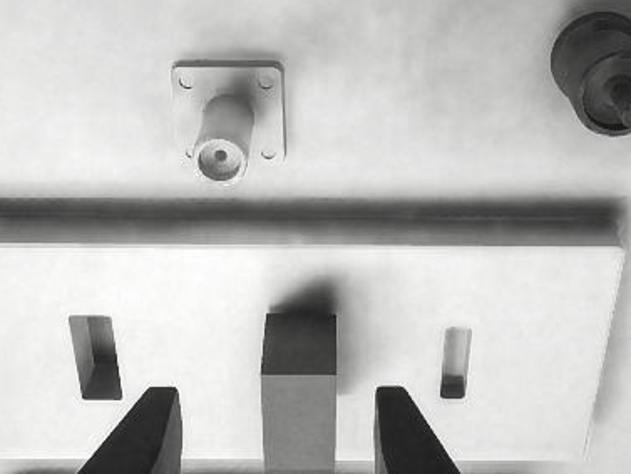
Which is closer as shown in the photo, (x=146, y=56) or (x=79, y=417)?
(x=146, y=56)

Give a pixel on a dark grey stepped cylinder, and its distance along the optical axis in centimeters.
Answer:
[613,82], 13.4 centimeters

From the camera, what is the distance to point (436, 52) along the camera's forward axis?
0.147m

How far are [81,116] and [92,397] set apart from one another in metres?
0.054

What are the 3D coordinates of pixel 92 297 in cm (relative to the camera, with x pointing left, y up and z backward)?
(3.8, -1.0, -16.3)

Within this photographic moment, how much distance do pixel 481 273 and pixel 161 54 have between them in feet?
0.209

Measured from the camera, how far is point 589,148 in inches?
6.12

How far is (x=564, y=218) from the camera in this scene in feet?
0.533

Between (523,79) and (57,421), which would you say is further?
(57,421)

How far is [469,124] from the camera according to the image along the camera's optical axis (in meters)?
0.153

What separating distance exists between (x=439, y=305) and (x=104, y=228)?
5.9 centimetres

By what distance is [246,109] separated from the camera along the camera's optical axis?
0.148m

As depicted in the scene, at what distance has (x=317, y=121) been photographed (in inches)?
6.04

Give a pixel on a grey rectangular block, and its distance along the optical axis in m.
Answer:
(298,374), 0.150 m

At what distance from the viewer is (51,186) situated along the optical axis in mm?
161

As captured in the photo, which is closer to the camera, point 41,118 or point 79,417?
point 41,118

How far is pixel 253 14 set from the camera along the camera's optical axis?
0.144m

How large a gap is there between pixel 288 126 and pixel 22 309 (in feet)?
0.185

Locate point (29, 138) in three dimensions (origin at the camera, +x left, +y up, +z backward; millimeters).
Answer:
(47, 16, -156)
